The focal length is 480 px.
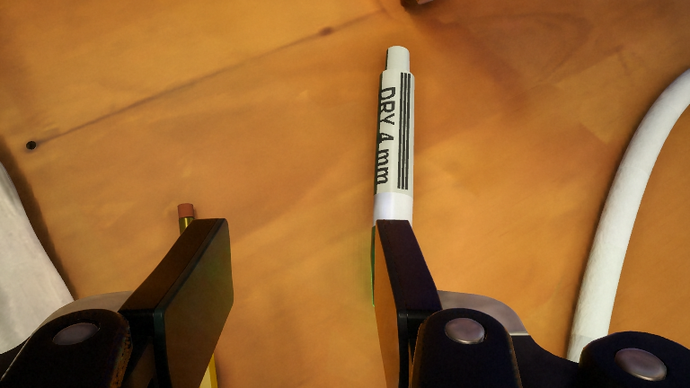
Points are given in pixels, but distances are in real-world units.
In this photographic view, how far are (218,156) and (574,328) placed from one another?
0.175m

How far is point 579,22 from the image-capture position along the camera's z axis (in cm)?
26.9

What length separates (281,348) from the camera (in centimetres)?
19.4

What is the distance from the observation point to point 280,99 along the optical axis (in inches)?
8.85

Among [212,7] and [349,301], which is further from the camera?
[212,7]

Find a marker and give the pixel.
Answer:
(399, 77)

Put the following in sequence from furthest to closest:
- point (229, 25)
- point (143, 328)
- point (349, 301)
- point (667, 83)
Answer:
point (667, 83) → point (229, 25) → point (349, 301) → point (143, 328)

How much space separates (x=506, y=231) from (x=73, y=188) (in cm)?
19.2

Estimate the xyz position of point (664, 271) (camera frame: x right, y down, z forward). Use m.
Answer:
(0.157, 0.038, 0.234)

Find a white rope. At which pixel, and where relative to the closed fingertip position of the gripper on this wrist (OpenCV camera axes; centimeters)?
(626, 202), offset (14.2, -1.0, 12.0)

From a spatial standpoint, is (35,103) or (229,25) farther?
(229,25)

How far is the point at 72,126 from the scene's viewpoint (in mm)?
205

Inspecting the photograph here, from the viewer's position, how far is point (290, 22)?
237 millimetres

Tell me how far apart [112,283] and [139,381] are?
5.66 inches

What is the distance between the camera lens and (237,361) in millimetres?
190

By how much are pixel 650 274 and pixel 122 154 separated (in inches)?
9.94

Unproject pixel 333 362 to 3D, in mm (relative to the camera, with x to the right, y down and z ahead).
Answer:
(-5, 69, 196)

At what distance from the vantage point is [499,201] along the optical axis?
9.03 inches

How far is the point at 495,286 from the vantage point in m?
0.217
